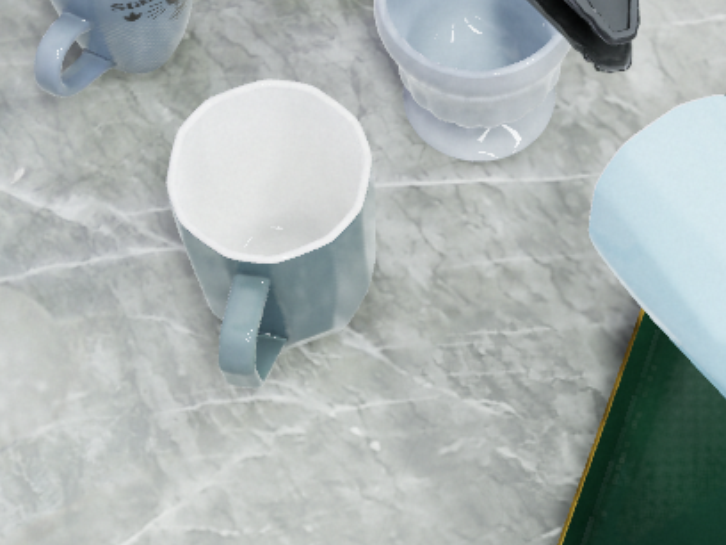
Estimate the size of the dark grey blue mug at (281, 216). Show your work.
Actual span ~ 11.4 cm
Edges: (242, 85), (318, 338)
Span in the image = sqrt((318 - 242)**2 + (338 - 85)**2) = 264 px
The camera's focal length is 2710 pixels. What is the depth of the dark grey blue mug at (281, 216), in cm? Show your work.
Distance from the camera = focal length * actual span / span in the image = 2710 * 11.4 / 264 = 117.0 cm
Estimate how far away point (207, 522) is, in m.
1.148
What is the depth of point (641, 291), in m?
0.990
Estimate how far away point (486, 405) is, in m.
1.178
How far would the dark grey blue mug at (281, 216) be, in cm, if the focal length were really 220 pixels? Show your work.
Distance from the camera = focal length * actual span / span in the image = 220 * 11.4 / 264 = 9.5 cm
